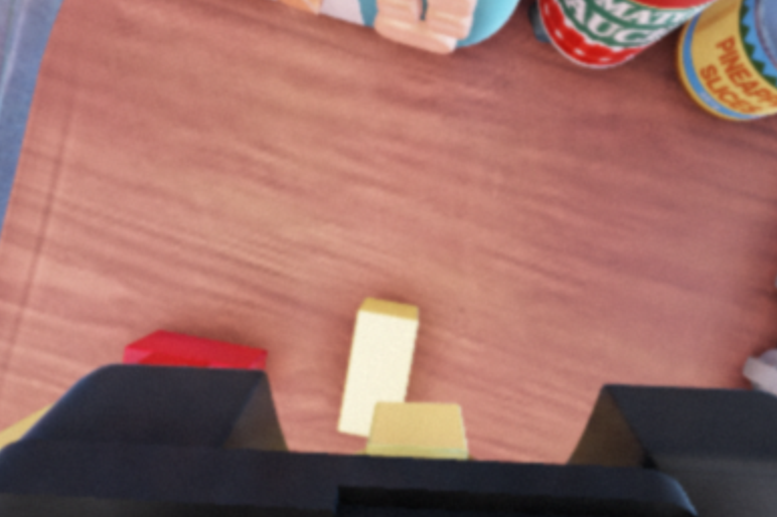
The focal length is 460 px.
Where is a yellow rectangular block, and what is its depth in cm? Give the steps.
Pixel: (387, 342)
Edge pixels: (348, 363), (408, 374)
Size in the image = √((408 − 348)² + (374 − 363)²) = 61 px
Physical size ≈ 2.9 cm
Depth = focal length × physical size ÷ size in the image = 460 × 2.9 ÷ 61 = 21.9 cm
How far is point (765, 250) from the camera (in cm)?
23.9
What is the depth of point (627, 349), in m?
0.244
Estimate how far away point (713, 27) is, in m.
0.202
